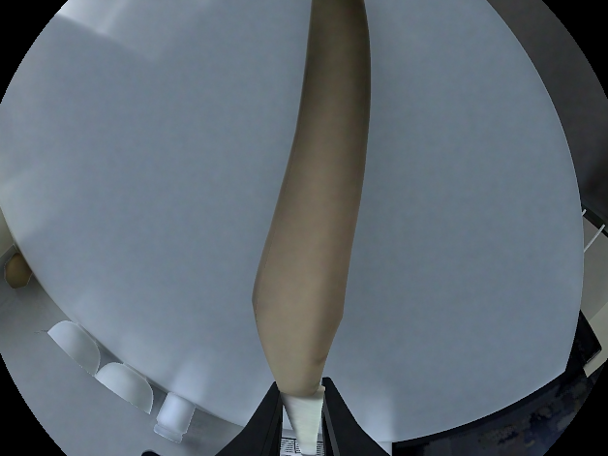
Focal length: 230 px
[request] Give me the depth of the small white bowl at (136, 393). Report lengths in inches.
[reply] 8.7 inches
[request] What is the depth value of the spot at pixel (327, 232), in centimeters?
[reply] 3.9 centimeters
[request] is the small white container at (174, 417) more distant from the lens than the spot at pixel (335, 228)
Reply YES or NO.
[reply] YES
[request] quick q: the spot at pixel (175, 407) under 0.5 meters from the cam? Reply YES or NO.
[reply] YES
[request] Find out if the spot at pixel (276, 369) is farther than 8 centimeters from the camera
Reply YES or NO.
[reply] NO
